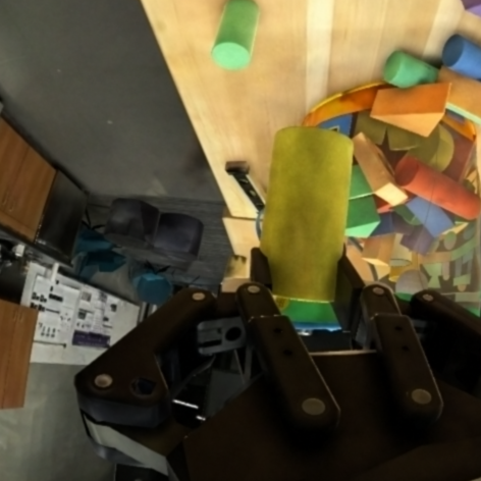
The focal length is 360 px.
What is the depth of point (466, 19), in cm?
29.5
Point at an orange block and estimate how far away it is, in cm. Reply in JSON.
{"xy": [423, 101], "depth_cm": 33.8}
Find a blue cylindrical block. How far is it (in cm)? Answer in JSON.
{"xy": [462, 61], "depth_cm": 30.7}
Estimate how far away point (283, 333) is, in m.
0.091
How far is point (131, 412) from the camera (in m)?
0.068
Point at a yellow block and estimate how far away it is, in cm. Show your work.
Location: (301, 184)
Edge pixels: (293, 299), (317, 126)
Size in the image = √((317 − 293)² + (299 − 126)²) = 175 px
Actual size ≈ 7.3 cm
Distance = focal length × actual size / size in the image = 360 × 7.3 / 175 = 15.0 cm
